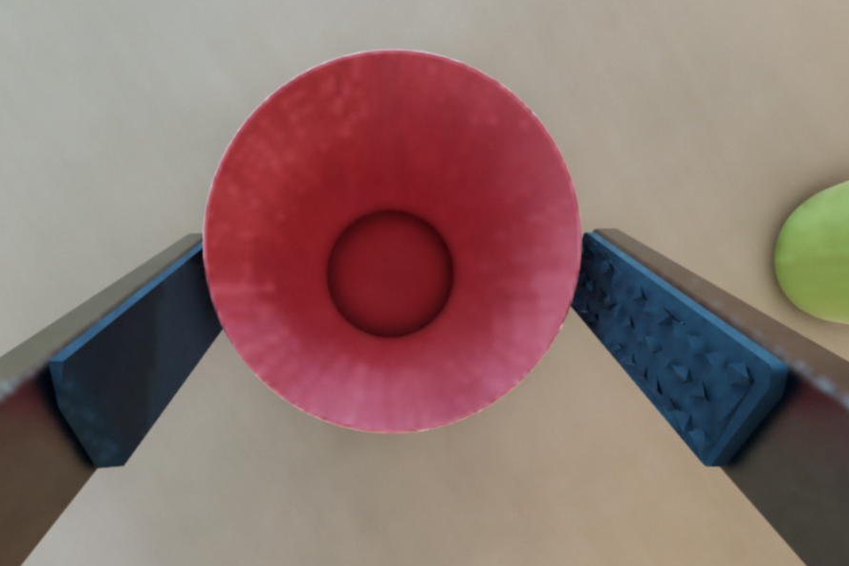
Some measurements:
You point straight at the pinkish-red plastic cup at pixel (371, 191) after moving 0.01 m to the left and 0.01 m up.
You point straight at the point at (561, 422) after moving 0.07 m to the right and 0.08 m down.
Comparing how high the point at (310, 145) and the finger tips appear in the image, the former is higher.
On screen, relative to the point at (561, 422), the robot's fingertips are higher.
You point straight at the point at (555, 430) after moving 0.07 m to the right and 0.08 m down.
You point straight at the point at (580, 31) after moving 0.07 m to the right and 0.06 m up.
